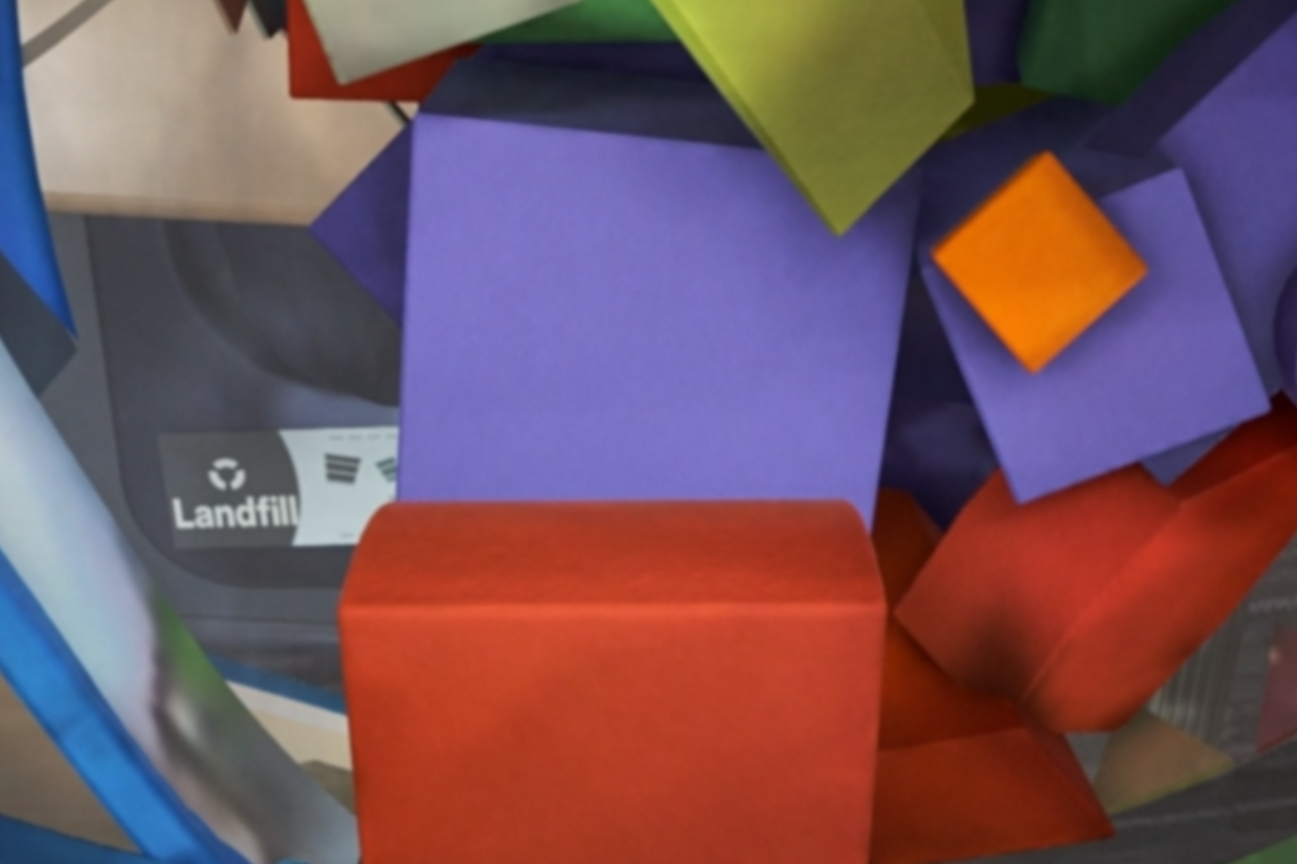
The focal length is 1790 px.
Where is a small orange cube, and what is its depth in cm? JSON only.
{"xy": [1053, 260], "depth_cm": 23.1}
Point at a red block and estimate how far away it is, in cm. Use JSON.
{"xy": [651, 709], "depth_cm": 12.0}
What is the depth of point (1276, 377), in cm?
25.2
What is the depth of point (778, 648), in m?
0.118
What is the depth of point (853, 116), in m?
0.229
